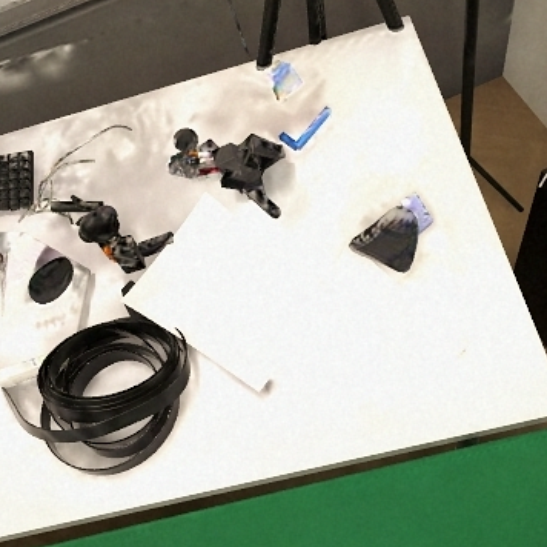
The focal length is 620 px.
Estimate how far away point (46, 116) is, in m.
1.554
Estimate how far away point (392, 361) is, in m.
0.887
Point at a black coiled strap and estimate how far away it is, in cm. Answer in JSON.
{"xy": [69, 401], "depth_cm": 83.2}
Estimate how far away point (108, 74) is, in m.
1.526
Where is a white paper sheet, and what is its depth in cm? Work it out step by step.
Location: (229, 278)
Edge pixels: (164, 247), (293, 348)
Span in pixels = sqrt((293 - 164)**2 + (348 - 247)**2) = 164 px
True span ~ 26.5 cm
Distance from the camera = focal length * true span / span in pixels = 620 * 26.5 / 164 = 100.2 cm
